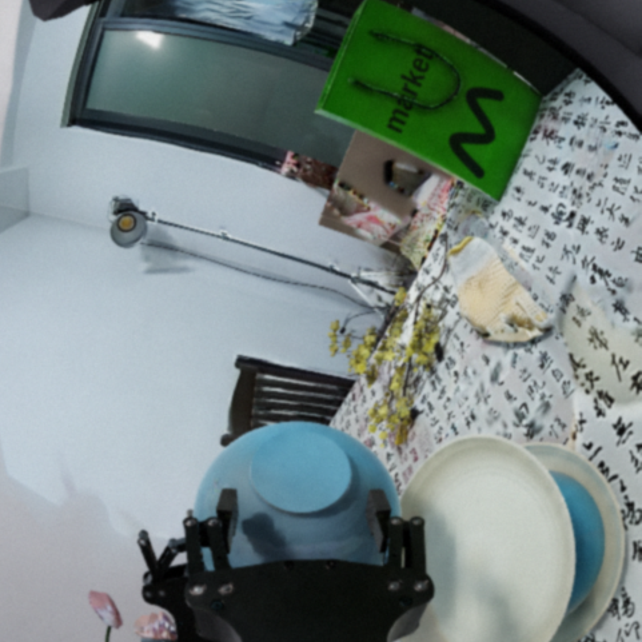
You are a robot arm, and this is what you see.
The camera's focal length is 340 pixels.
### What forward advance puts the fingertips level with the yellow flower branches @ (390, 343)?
32.8 centimeters

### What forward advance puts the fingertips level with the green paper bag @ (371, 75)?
22.2 centimeters

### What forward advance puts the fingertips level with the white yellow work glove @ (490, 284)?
22.1 centimeters

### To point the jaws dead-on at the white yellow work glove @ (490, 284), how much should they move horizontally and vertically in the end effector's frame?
right: 23.4 centimeters, up: 10.6 centimeters

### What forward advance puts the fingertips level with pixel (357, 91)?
23.1 centimeters

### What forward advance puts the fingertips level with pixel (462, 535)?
4.2 centimeters

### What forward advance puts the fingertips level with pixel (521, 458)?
2.2 centimeters

